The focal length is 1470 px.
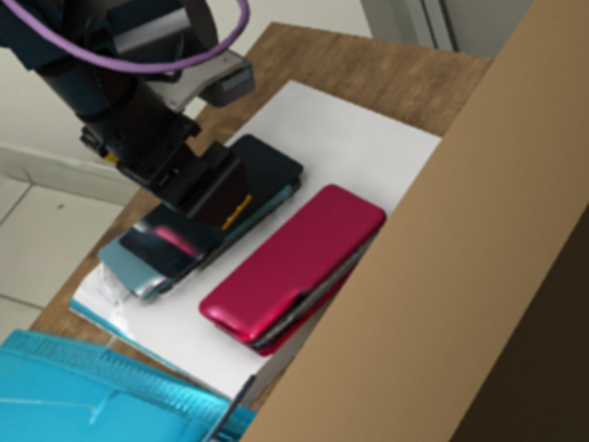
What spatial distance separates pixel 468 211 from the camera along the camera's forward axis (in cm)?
69.6

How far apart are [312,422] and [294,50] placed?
31.62 inches

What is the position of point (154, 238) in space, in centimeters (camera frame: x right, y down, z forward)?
(-11.6, 1.5, 122.1)

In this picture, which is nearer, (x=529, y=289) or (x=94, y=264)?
(x=529, y=289)

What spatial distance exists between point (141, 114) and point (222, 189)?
0.084 meters

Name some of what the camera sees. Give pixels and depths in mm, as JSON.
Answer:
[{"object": "grey-green phone", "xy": [125, 268], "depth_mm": 1211}, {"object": "crimson phone case", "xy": [331, 227], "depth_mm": 1154}]

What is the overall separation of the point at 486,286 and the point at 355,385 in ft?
0.247

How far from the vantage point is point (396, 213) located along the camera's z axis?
2.328 ft

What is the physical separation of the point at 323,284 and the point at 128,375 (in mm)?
176

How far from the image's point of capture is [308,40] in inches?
55.28

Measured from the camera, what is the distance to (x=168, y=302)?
3.907ft

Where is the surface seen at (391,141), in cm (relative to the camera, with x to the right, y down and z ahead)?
(8.2, -6.7, 124.3)

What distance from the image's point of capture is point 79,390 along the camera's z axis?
1177mm

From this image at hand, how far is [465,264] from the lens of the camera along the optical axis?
2.209 feet

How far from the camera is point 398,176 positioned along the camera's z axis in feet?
3.973

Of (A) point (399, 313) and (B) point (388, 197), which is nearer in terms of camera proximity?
(A) point (399, 313)

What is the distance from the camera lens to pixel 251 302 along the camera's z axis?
1.125 metres

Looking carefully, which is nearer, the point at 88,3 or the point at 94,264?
the point at 88,3
